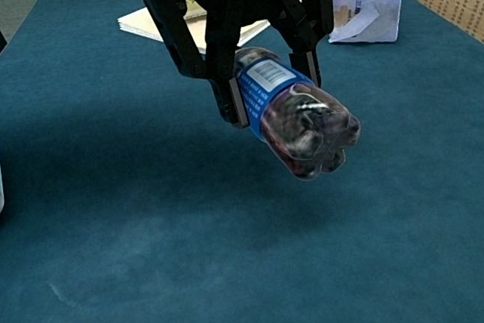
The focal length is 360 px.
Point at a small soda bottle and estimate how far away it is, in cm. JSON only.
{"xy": [292, 101], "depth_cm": 23.3}
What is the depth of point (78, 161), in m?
0.362
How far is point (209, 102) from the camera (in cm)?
43.3
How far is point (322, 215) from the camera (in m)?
0.305
